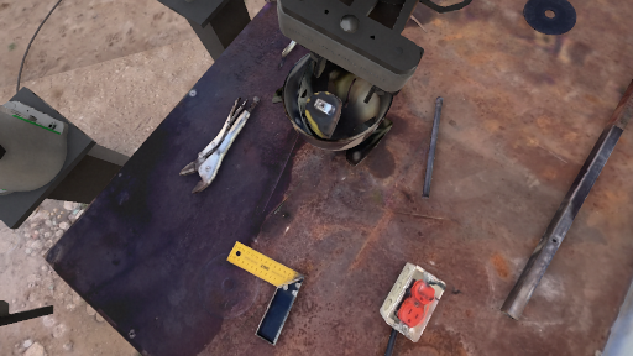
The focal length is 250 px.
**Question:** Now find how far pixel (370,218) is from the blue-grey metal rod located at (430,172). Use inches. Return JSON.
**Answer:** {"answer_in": 5.8}

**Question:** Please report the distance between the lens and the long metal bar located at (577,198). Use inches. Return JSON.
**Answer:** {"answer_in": 17.7}

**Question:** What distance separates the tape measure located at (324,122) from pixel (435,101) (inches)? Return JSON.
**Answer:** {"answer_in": 10.1}

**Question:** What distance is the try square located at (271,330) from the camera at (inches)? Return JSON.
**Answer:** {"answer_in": 17.1}

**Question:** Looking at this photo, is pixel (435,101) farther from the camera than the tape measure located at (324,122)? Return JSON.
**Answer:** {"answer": true}

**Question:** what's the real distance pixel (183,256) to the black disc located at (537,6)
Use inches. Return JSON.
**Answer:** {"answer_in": 36.9}

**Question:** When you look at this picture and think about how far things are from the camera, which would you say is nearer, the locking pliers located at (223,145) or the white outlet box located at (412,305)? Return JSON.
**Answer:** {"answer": "white outlet box"}

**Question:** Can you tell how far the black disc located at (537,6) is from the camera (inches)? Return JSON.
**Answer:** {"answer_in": 22.3}

